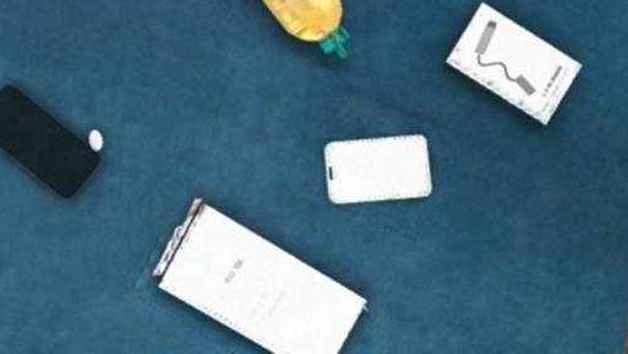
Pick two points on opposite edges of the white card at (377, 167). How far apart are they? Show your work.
Real span ≈ 5.7 cm
Endpoints: (375, 139), (380, 199)
Apparent span = sqrt((380 - 375)^2 + (199 - 139)^2) = 60 px
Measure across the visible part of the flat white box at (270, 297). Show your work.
Real span ≈ 17.2 cm
Endpoints: (181, 244), (343, 341)
Apparent span = sqrt((343 - 181)^2 + (341 - 244)^2) = 189 px
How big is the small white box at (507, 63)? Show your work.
Real span ≈ 11.2 cm
Endpoints: (461, 34), (562, 97)
Apparent span = sqrt((562 - 461)^2 + (97 - 34)^2) = 119 px
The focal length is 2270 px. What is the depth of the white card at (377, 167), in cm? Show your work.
Distance from the camera = focal length * real span / apparent span = 2270 * 5.7 / 60 = 215.7 cm
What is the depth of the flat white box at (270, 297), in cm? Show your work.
Distance from the camera = focal length * real span / apparent span = 2270 * 17.2 / 189 = 206.6 cm
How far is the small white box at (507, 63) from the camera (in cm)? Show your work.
Distance from the camera = focal length * real span / apparent span = 2270 * 11.2 / 119 = 213.6 cm
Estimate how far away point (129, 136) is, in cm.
210.8
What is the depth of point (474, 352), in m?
2.10
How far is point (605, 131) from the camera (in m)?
2.17
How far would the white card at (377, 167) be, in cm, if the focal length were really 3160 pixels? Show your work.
Distance from the camera = focal length * real span / apparent span = 3160 * 5.7 / 60 = 300.2 cm
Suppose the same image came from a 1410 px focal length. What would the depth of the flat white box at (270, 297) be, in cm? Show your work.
Distance from the camera = focal length * real span / apparent span = 1410 * 17.2 / 189 = 128.3 cm
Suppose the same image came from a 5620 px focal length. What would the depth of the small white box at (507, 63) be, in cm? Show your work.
Distance from the camera = focal length * real span / apparent span = 5620 * 11.2 / 119 = 528.9 cm
